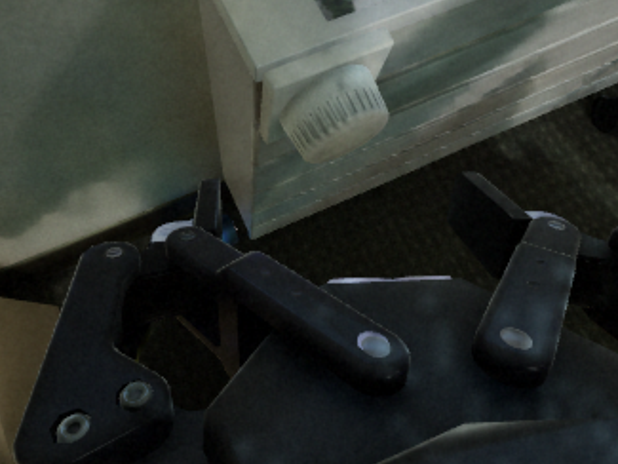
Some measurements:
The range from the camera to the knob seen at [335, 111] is ten inches.
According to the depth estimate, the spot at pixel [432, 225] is thirty-five inches from the camera.
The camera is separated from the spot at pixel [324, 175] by twenty inches.
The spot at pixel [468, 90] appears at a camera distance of eighteen inches.
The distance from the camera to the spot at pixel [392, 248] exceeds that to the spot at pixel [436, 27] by twenty-three inches.
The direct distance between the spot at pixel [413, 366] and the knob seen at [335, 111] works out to seven inches.
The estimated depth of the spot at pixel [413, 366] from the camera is three inches.
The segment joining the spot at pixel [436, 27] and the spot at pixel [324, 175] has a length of nine inches.
